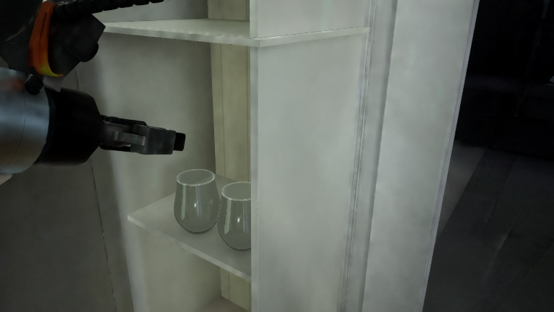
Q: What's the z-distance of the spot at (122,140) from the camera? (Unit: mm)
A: 393 millimeters
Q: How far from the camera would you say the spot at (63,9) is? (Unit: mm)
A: 316 millimeters
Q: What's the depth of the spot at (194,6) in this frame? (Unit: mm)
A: 819 millimeters
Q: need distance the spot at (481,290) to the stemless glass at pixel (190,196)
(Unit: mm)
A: 1092 millimeters
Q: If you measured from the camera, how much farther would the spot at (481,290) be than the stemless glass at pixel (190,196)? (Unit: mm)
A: 613 millimeters
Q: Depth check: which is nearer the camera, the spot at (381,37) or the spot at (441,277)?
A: The spot at (381,37)
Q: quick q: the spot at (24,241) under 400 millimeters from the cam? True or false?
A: False
